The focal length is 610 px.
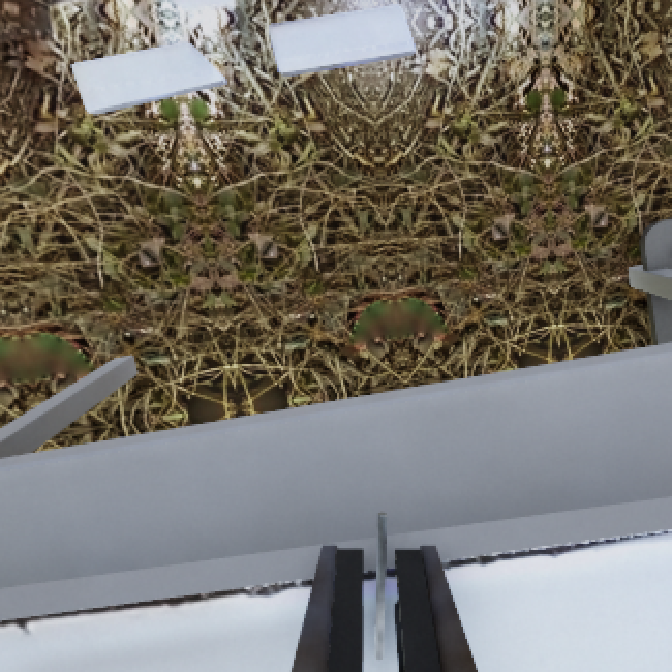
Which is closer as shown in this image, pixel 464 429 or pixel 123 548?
pixel 464 429

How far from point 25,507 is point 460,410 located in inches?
10.38

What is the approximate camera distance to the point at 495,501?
0.372m

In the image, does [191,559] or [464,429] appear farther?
[191,559]

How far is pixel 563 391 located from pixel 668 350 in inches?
2.58

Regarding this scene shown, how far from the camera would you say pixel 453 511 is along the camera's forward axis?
0.374 meters

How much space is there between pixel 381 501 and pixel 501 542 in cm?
18.3

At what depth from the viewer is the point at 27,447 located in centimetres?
63.1

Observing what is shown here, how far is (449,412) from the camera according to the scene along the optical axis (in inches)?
14.22

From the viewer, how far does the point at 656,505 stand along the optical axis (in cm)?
20.1

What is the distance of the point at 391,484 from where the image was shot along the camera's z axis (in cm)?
37.2

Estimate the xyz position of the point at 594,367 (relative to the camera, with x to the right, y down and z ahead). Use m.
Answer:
(0.150, 0.017, 0.352)

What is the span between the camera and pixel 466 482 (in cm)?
37.0

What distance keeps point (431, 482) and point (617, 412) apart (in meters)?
0.116

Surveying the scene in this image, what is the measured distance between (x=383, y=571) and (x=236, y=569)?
4.9 cm

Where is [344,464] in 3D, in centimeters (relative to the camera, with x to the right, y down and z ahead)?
(0.6, 7.4, 37.1)

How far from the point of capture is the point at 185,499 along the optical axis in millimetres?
380

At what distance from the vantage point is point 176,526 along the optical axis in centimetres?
38.4

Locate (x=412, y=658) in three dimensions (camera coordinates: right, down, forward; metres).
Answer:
(0.017, 0.070, 0.142)

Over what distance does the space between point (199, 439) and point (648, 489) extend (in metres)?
0.266
